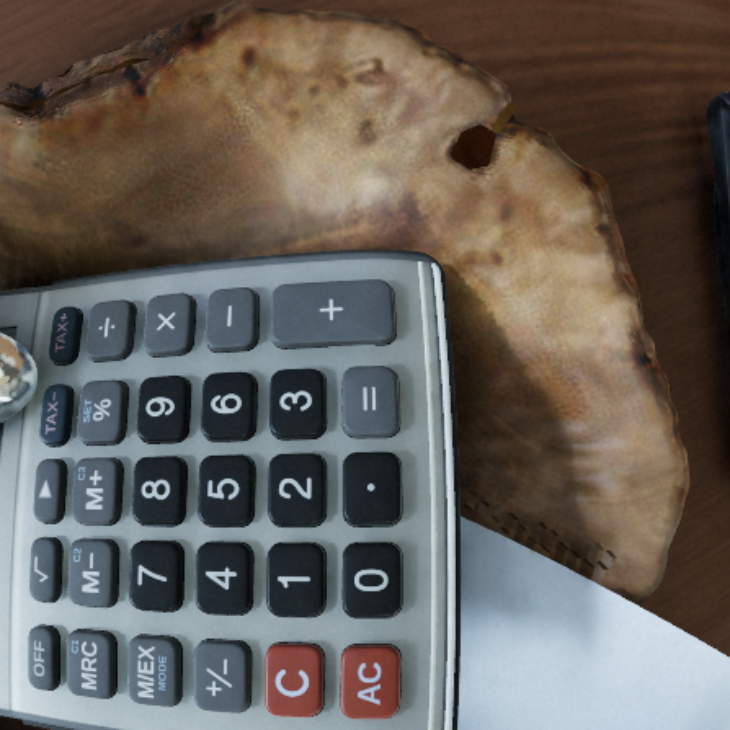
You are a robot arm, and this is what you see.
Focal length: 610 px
- If I'm looking through this camera, how far away is the calculator @ <221, 471>?
- 4.4 in
- What's the camera depth reading for the point at <330, 668>?
- 4.0 in
- Give the depth of the point at <116, 373> relative to the camera.
- 4.8 in
- Of the point at <97, 717> and the point at <227, 90>, which sits deeper in the scene?
- the point at <227, 90>
- At what distance from the camera does the point at <222, 173> appear?
- 5.3 in
- Which has more distance from the camera: the point at <707, 649> or the point at <729, 539>?
- the point at <729, 539>
